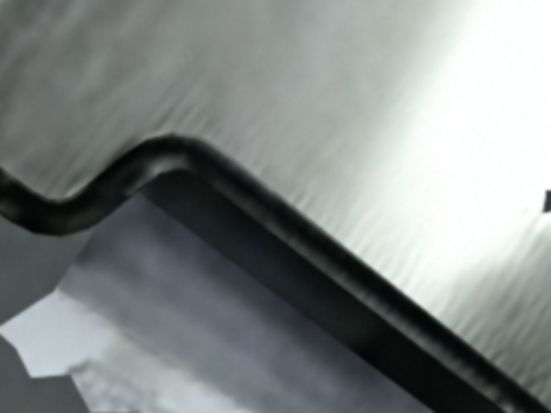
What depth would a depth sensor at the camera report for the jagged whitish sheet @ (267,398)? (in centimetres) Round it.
35
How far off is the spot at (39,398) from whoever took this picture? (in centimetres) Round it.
48
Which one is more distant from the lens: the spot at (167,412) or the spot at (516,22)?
spot at (167,412)
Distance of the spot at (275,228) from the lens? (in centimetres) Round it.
26
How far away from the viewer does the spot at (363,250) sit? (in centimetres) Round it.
27
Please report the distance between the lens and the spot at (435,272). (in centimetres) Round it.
28
